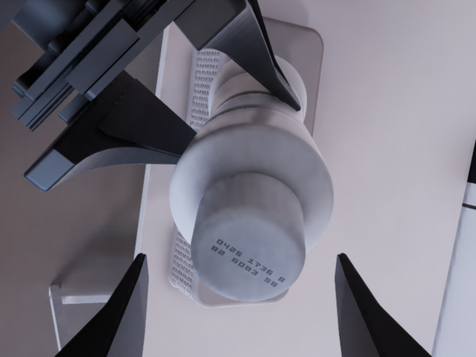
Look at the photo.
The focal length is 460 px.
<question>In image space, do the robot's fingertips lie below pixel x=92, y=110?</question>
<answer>yes</answer>
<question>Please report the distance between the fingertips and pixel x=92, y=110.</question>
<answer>94 millimeters</answer>
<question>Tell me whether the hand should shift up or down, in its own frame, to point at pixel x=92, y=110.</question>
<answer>up</answer>
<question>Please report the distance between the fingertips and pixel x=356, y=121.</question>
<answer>348 millimeters</answer>
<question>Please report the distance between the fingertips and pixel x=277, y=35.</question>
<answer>239 millimeters</answer>
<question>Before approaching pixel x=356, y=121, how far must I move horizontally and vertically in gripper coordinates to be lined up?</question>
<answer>right: 122 millimeters, then down: 55 millimeters</answer>
